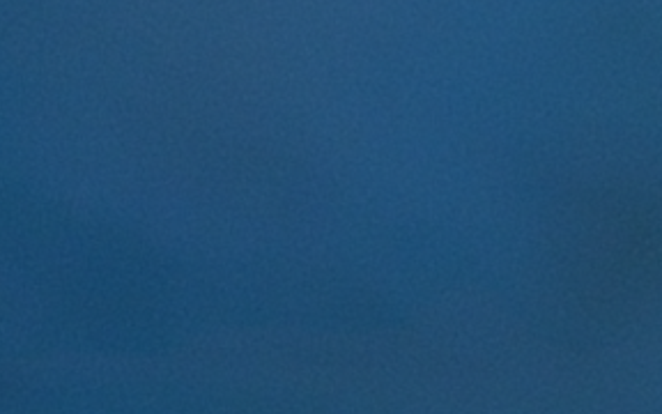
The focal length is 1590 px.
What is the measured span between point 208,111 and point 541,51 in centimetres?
1.3

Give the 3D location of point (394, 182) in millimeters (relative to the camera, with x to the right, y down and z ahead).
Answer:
(2, -1, 61)

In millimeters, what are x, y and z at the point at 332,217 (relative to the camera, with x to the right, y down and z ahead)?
(0, 0, 61)

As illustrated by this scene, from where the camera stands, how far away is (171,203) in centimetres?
6.1

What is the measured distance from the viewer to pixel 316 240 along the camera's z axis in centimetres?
6.1

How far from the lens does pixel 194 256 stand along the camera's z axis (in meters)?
0.061

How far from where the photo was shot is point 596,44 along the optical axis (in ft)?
0.198

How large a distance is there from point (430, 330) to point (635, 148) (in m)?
0.010

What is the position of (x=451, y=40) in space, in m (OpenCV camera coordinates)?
(0.005, -0.006, 0.060)

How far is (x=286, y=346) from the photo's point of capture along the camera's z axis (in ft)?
0.200

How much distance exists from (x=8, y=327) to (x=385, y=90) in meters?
0.017

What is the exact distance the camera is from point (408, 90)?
60mm

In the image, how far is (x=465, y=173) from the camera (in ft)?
0.199

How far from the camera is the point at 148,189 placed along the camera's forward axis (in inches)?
2.38

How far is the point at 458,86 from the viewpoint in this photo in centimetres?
6.1
